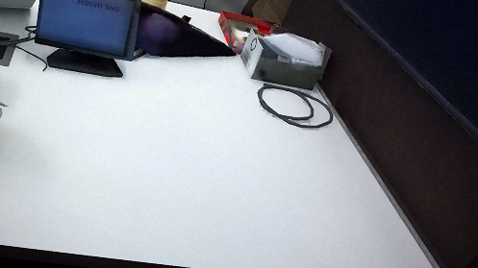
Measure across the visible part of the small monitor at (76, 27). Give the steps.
Real size ≈ 25.0 cm
Endpoints: (36, 21), (136, 37)
Apparent size = sqrt((136 - 36)^2 + (37 - 21)^2) = 101 px
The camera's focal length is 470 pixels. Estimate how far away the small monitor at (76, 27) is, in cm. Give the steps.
Distance = focal length * real size / apparent size = 470 * 25.0 / 101 = 116.3 cm
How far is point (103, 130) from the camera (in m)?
1.036
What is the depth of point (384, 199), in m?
1.115
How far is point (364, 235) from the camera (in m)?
0.985
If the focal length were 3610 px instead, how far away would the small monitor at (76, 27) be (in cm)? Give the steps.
Distance = focal length * real size / apparent size = 3610 * 25.0 / 101 = 893.6 cm
